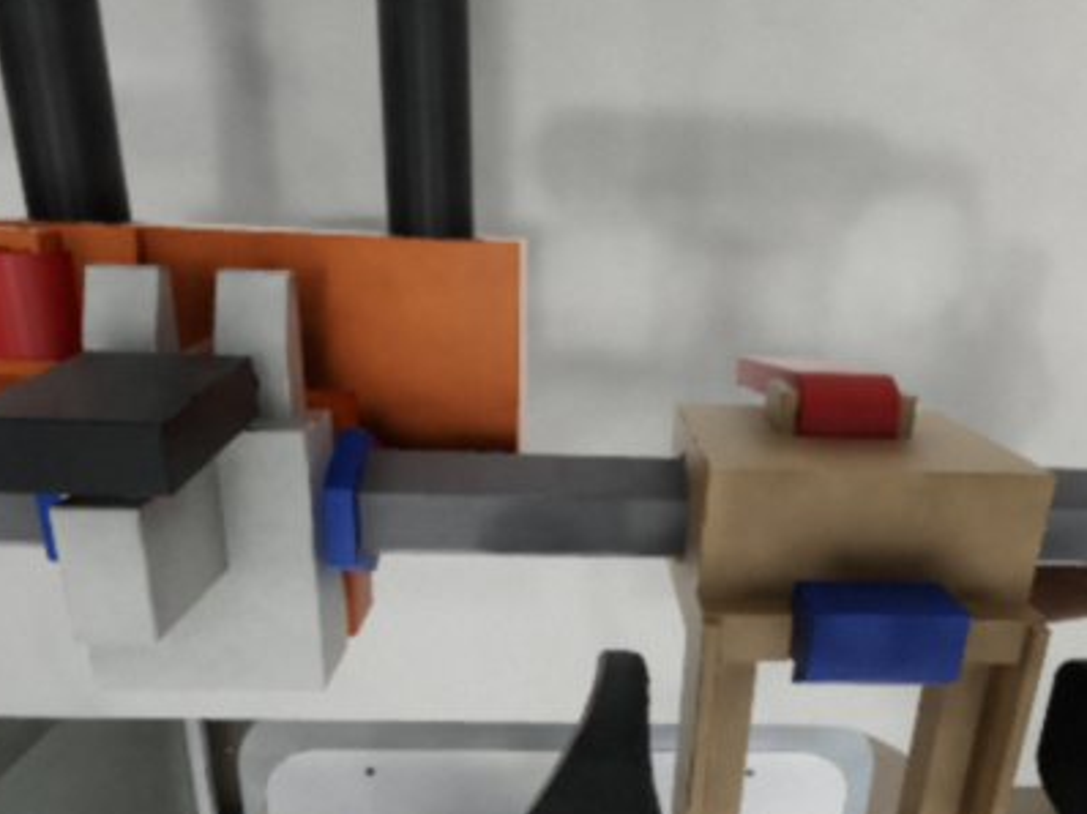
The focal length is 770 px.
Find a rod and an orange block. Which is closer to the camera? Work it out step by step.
Rod: pixel (413, 23), depth: about 11.9 cm
Orange block: pixel (143, 419), depth: about 8.3 cm
Compare the depths: 8.3 < 11.9
Closer: orange block
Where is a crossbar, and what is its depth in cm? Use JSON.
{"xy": [561, 495], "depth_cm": 12.0}
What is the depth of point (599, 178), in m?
0.210
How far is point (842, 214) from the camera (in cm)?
21.5
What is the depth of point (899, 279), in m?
0.222
